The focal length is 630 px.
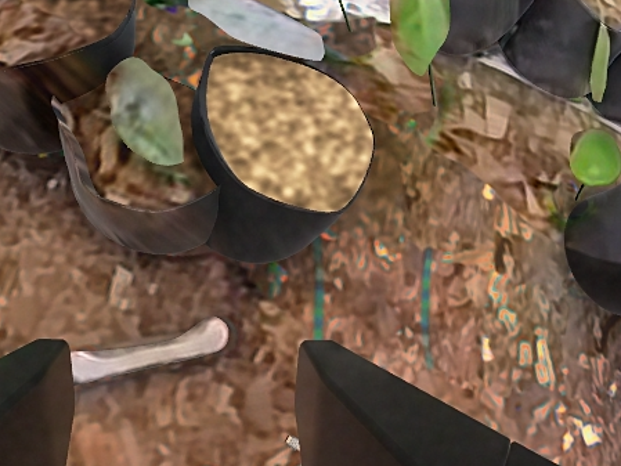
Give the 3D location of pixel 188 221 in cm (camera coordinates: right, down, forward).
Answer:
(-5.8, -0.5, 29.4)

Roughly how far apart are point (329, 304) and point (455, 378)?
10.3 cm

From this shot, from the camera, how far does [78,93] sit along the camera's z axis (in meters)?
0.286

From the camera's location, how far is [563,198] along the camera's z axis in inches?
18.90

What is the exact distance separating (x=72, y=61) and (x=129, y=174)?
0.059 m

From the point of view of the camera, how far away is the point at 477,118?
0.460 m

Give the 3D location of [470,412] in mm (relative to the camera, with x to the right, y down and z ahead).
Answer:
(111, 118, 405)

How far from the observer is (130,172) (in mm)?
283

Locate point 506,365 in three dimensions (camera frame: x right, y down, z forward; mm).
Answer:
(143, 93, 433)

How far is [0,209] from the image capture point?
0.330 meters

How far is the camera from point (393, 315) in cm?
40.9

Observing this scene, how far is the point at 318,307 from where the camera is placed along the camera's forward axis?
39.0 cm

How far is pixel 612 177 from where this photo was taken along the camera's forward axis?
340 millimetres

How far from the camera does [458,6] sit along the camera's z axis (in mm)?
413
